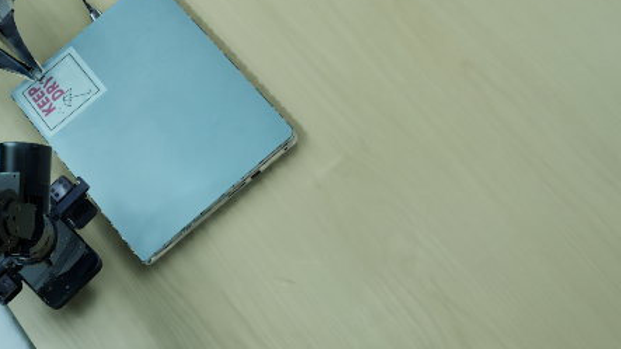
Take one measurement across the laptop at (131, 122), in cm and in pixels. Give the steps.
Actual span ≈ 22.7 cm
Edges: (72, 173), (220, 49)
Span in pixels = √((220 - 72)² + (173 - 49)²) = 193 px
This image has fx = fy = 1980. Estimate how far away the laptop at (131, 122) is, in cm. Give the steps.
Distance = focal length × actual span / span in pixels = 1980 × 22.7 / 193 = 232.9 cm
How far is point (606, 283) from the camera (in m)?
2.023
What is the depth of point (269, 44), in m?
2.336
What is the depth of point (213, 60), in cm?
232.7
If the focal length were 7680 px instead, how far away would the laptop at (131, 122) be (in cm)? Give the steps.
Distance = focal length × actual span / span in pixels = 7680 × 22.7 / 193 = 903.3 cm
